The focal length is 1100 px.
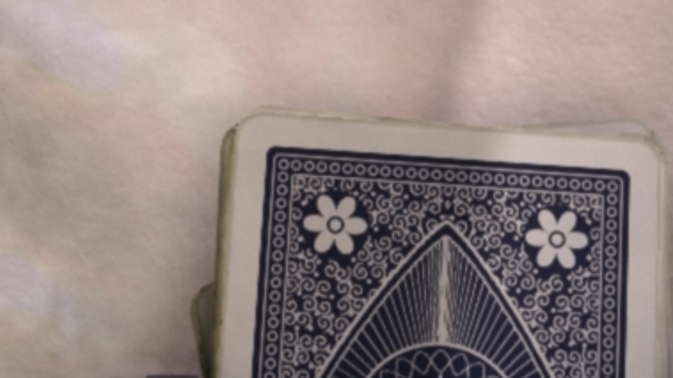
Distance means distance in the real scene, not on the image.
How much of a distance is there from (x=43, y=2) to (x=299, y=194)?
0.197ft

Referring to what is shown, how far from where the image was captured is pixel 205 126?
189 millimetres

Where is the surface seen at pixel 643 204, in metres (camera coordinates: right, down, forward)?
(0.045, 0.002, 0.163)

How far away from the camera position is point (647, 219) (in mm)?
163

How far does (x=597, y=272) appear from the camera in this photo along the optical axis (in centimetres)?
16.1

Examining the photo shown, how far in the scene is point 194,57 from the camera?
0.190m

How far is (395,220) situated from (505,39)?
54 mm

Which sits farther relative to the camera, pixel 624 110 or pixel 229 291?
pixel 624 110

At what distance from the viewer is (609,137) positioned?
0.164m

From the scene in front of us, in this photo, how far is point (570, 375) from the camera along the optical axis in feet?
0.524

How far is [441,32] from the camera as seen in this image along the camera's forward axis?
198mm

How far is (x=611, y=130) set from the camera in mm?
170

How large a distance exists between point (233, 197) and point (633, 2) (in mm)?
84

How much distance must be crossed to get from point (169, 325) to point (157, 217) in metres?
0.019

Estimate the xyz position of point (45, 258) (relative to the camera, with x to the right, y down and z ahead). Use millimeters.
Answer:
(-49, 12, 185)

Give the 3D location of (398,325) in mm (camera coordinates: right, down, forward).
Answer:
(9, 19, 158)

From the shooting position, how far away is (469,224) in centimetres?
16.0

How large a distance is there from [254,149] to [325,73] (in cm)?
4.1

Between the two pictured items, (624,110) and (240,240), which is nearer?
(240,240)
